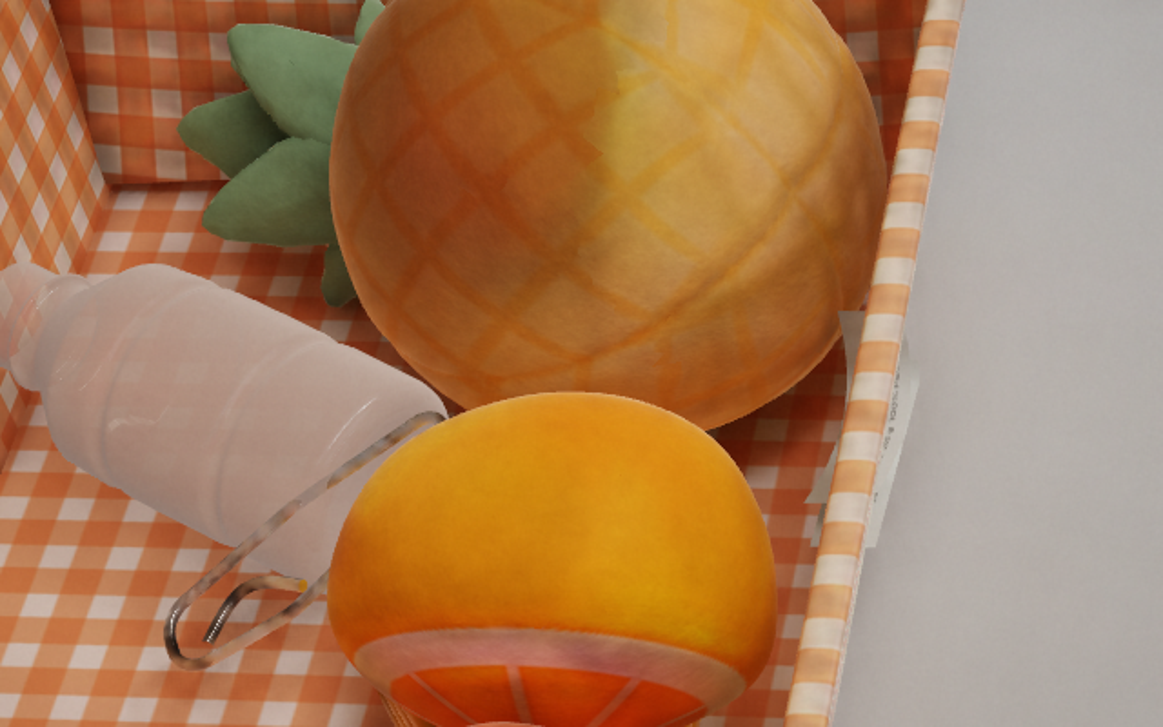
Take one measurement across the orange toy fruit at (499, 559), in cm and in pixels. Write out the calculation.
True size ≈ 5.8 cm
Edges: (330, 559), (773, 559)
Size in pixels = 773 - 330 = 443 px
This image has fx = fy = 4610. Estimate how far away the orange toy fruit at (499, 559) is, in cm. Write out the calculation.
Distance = focal length · true size / size in pixels = 4610 · 5.8 / 443 = 60.4 cm
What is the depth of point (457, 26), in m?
0.660
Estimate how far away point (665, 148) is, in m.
0.649
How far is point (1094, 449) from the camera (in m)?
0.701
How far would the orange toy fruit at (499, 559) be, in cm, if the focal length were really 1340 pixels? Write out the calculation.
Distance = focal length · true size / size in pixels = 1340 · 5.8 / 443 = 17.5 cm
